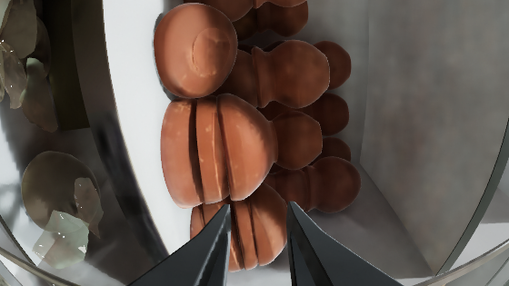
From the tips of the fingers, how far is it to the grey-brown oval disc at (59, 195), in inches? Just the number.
12.3
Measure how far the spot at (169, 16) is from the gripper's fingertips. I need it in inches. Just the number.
6.1
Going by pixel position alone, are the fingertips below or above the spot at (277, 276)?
above
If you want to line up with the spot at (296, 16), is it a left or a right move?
right
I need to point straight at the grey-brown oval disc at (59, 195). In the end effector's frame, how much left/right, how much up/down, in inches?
left: 11.3 / down: 3.4
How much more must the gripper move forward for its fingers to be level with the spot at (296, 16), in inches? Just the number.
10.5
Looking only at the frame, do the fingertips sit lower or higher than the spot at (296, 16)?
lower
